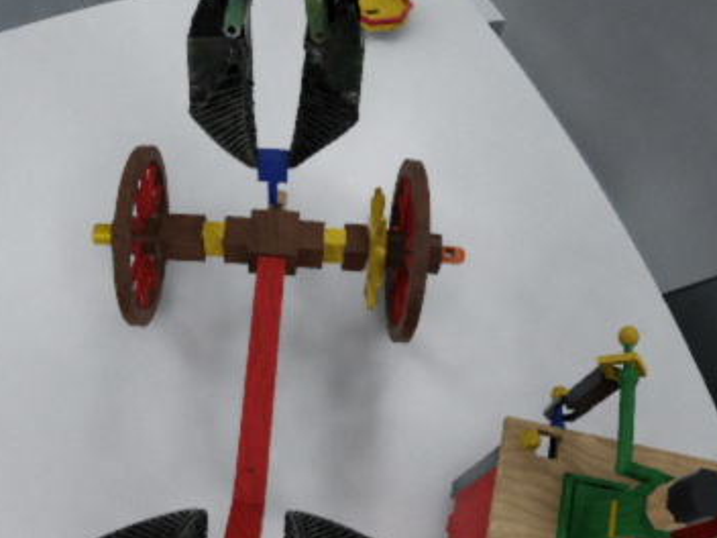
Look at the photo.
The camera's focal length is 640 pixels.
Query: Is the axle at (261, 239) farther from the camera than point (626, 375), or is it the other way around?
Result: the axle at (261, 239)
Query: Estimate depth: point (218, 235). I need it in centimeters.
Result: approximately 33.0 cm
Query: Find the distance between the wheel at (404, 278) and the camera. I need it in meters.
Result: approximately 0.336 m
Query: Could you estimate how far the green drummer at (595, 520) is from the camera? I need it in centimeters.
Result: approximately 21.2 cm
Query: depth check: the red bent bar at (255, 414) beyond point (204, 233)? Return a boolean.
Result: false
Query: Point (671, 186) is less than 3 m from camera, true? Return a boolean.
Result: true
